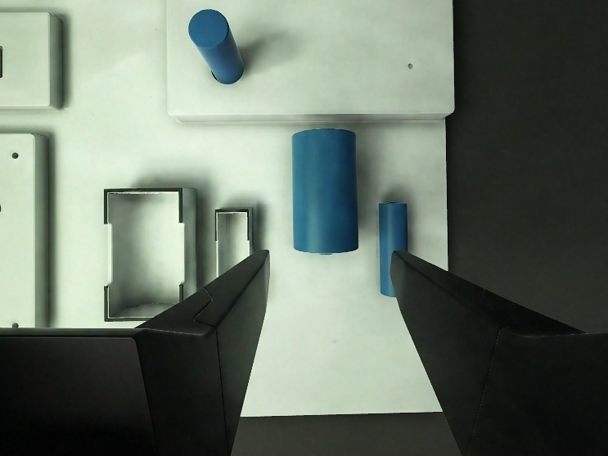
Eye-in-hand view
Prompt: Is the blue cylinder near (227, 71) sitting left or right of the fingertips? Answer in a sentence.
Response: With respect to the fingers, the blue cylinder near (227, 71) is located on the left.

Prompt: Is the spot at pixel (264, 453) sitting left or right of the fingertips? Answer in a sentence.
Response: With respect to the fingers, the spot at pixel (264, 453) is located on the left.

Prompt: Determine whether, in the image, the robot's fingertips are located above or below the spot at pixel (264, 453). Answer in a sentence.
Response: The robot's fingertips appear above the spot at pixel (264, 453) in the image.

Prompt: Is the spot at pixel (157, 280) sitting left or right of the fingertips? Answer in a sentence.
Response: With respect to the fingers, the spot at pixel (157, 280) is located on the left.

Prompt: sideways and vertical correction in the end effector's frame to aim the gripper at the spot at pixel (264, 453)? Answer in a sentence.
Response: The in-plane displacement from the gripper axis to the spot at pixel (264, 453) amounts to 3.2 cm to the left and 13.8 cm down.

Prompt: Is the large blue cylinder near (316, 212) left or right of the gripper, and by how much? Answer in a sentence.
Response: The left/right displacement of the large blue cylinder near (316, 212) relative to the tool tip is 0.4 cm to the left.

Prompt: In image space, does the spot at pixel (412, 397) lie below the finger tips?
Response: Yes.

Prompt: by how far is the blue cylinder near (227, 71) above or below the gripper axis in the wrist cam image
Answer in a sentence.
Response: The vertical component of the blue cylinder near (227, 71)'s offset from the gripper axis, in the wrist image, is 7.1 cm up.

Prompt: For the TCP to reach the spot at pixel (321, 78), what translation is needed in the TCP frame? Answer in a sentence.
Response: To bring the fingertips to the spot at pixel (321, 78), the gripper must move 0.0 cm to the left, 6.9 cm up and 7.0 cm forward.

